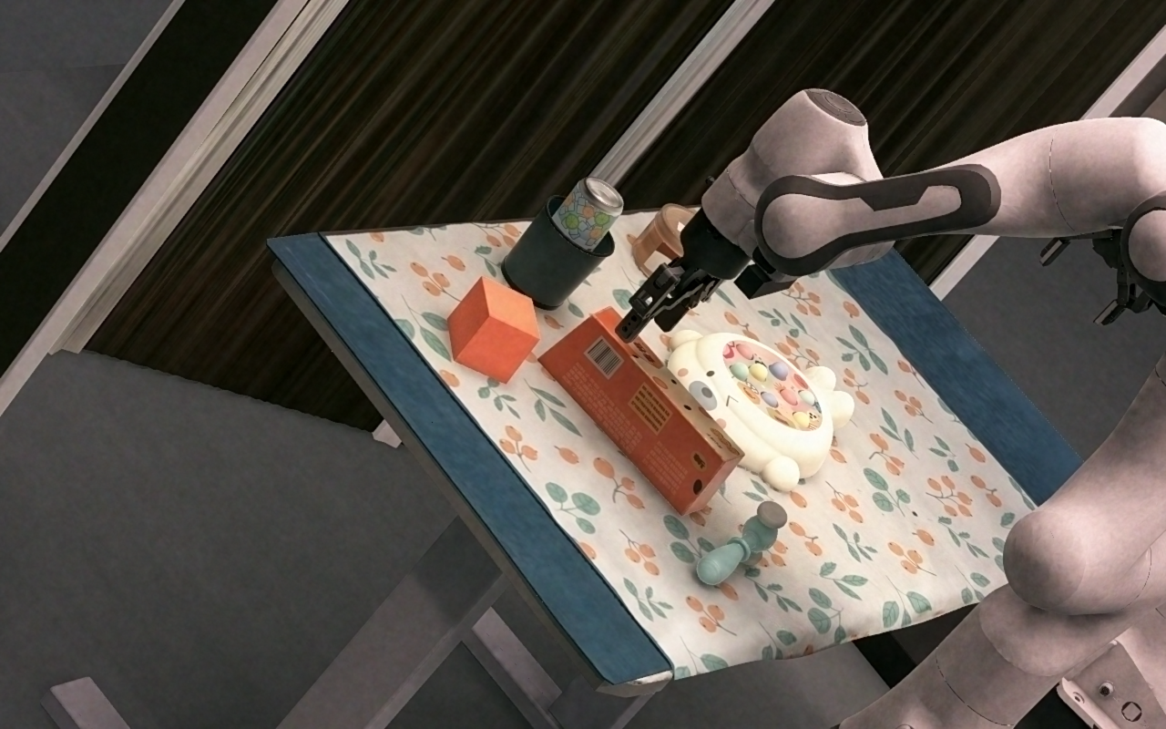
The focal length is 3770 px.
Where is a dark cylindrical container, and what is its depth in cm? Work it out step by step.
Position in the image: (529, 261)
Endpoints: (525, 231), (585, 279)
Span in pixels = √((585 − 525)² + (279 − 231)²) = 77 px
Physical span ≈ 8.3 cm
Distance from the camera = focal length × physical span / span in pixels = 3770 × 8.3 / 77 = 406.4 cm
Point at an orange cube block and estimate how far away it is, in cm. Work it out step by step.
Position in the image: (487, 322)
Endpoints: (474, 369), (511, 289)
Span in pixels = √((511 − 474)² + (369 − 289)²) = 88 px
Physical span ≈ 9.6 cm
Distance from the camera = focal length × physical span / span in pixels = 3770 × 9.6 / 88 = 411.3 cm
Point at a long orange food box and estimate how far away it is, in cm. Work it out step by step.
Position in the image: (674, 426)
Endpoints: (572, 330), (718, 489)
Span in pixels = √((718 − 572)² + (489 − 330)²) = 216 px
Physical span ≈ 22.8 cm
Distance from the camera = focal length × physical span / span in pixels = 3770 × 22.8 / 216 = 397.9 cm
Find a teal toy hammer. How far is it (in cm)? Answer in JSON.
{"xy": [709, 570], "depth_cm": 387.0}
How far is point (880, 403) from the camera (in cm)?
445.1
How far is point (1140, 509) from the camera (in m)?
3.605
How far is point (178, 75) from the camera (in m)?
3.780
